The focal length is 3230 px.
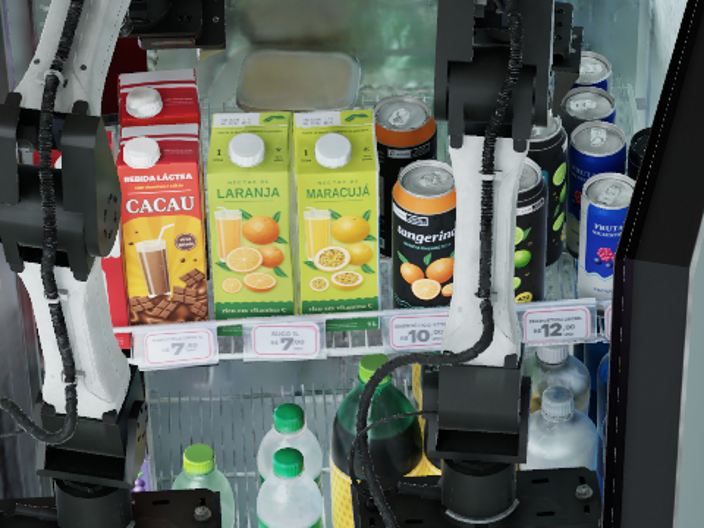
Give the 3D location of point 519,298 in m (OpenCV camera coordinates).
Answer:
(0.153, 0.031, 2.947)

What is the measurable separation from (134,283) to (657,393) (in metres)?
0.969

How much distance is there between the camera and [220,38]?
2.656 meters

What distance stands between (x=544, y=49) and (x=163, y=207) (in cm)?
47.8

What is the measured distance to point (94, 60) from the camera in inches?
94.69

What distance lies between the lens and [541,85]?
2534mm

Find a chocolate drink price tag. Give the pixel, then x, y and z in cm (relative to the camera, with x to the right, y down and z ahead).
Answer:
[153, 354], at (-18.1, 8.2, 294.2)

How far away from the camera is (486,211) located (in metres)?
2.567

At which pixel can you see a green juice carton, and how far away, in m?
(339, 282), 2.929 m

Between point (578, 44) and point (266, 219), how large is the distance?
31.8cm

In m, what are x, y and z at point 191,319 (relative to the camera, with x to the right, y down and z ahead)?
(-0.146, 0.050, 2.943)

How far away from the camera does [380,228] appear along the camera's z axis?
3.021 meters

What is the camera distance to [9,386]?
2.902 metres

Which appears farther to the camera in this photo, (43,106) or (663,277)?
(43,106)

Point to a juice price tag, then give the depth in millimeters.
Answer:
[273, 346], 2947 millimeters

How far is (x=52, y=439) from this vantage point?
254.6 cm

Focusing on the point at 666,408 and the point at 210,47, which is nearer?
the point at 666,408

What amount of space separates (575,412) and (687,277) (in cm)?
114.2

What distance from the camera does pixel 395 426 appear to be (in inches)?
120.02

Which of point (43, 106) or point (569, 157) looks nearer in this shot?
point (43, 106)
